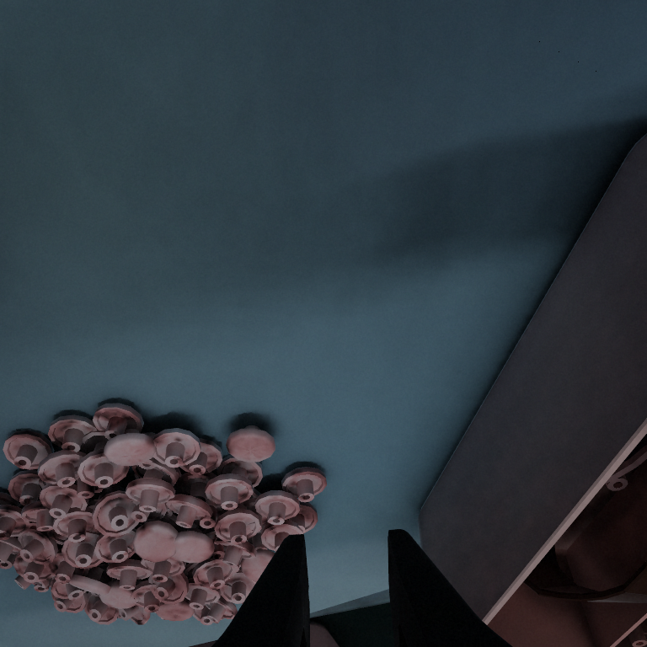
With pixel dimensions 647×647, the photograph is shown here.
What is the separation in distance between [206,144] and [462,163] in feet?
0.20

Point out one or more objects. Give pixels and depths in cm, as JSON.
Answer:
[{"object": "pink disc", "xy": [69, 426], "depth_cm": 20.5}]

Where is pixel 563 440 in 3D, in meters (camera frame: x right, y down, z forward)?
(0.057, 0.028, 0.150)

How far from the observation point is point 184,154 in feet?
0.51

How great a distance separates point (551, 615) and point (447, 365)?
0.346 ft

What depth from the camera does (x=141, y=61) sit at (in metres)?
0.14

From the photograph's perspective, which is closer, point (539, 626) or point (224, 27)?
point (224, 27)

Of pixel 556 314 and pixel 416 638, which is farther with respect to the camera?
pixel 556 314

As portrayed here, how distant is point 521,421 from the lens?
17.2 cm

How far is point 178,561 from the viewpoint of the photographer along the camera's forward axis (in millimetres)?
228

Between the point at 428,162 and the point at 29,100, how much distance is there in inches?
3.73

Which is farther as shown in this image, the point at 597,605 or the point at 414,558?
the point at 597,605

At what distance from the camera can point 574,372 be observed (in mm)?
152

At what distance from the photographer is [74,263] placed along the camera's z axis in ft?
0.56

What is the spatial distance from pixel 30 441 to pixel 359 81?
0.513 feet

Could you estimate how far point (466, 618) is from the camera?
75mm

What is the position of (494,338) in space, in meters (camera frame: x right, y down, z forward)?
(0.051, 0.004, 0.189)

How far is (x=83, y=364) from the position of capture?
0.636ft
